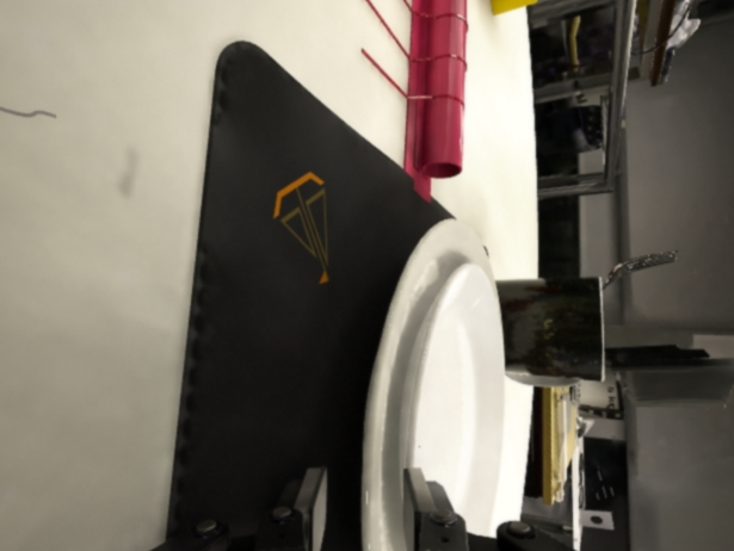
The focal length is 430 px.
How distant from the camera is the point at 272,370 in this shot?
15.1 cm

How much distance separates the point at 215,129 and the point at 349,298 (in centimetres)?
9.4

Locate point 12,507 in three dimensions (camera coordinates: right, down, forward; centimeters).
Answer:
(-7.0, 4.6, 8.5)

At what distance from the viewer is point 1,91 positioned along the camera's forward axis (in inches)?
3.38

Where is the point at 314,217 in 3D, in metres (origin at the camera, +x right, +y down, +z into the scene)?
(-0.021, -0.023, 0.176)

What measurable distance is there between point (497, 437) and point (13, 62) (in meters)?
0.341

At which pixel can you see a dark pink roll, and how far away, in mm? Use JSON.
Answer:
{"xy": [429, 10], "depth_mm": 290}

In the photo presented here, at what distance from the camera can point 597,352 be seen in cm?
33.4

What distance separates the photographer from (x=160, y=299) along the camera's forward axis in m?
0.115

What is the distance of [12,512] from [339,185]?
5.91 inches

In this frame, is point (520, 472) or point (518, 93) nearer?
point (520, 472)

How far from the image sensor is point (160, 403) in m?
0.115

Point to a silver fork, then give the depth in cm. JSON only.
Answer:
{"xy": [624, 267], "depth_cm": 37.9}

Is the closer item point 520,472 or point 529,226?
point 520,472

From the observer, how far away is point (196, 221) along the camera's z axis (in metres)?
0.126

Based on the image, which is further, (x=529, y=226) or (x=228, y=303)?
(x=529, y=226)

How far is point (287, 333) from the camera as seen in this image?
158 mm

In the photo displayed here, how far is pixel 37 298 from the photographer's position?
9.0cm

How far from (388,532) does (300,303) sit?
11.8 centimetres
